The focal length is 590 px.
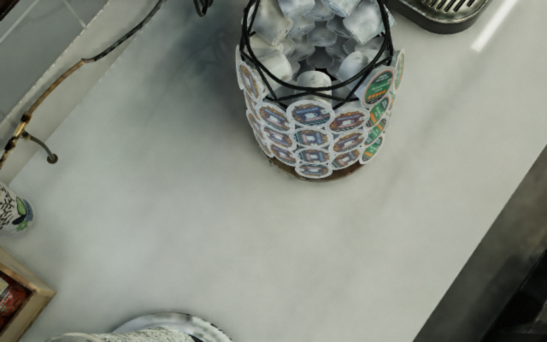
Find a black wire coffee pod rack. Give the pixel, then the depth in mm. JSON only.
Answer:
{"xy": [255, 61], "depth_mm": 599}

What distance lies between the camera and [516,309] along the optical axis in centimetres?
147.3

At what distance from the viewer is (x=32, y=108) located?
2.465 ft

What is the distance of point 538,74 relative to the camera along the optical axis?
2.796ft

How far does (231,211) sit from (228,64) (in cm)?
22.9

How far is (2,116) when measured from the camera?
790 millimetres

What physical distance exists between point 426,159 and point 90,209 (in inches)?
19.24

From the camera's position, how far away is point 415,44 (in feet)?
2.897

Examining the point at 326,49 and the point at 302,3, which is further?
the point at 326,49

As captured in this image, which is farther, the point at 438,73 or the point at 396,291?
the point at 438,73

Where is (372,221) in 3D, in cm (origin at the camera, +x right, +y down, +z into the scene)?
(13.7, 7.0, 81.7)

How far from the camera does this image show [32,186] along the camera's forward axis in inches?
34.54

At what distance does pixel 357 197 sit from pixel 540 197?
1.045 m

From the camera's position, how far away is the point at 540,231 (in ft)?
5.363

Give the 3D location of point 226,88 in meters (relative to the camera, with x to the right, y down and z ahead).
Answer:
(-0.070, -0.125, 0.892)

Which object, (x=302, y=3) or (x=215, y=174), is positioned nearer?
(x=302, y=3)

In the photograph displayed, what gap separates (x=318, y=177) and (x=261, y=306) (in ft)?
0.629

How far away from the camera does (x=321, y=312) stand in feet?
2.592
